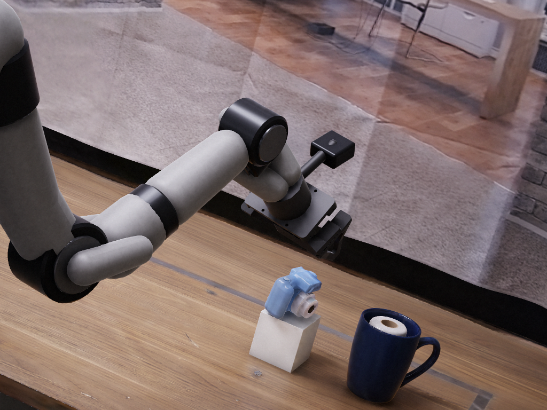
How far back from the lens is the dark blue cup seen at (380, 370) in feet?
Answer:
Estimated at 5.7 ft.
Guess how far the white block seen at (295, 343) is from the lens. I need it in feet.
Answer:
Roughly 5.9 ft.
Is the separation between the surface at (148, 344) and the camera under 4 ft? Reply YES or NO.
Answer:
NO
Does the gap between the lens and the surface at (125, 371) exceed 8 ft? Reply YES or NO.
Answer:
NO
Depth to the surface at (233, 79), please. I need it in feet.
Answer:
The surface at (233, 79) sits about 7.1 ft away.
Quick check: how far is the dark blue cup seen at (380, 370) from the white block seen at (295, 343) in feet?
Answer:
Looks like 0.4 ft.
